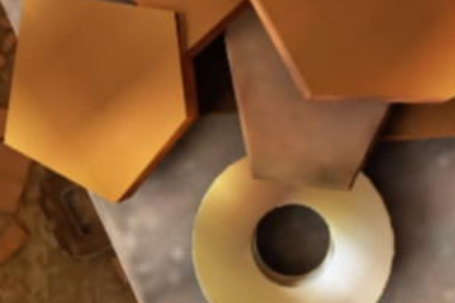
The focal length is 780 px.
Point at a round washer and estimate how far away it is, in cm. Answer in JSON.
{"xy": [350, 288], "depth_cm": 17.2}
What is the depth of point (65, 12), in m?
0.177
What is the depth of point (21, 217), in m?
0.877
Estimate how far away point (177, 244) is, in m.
0.189
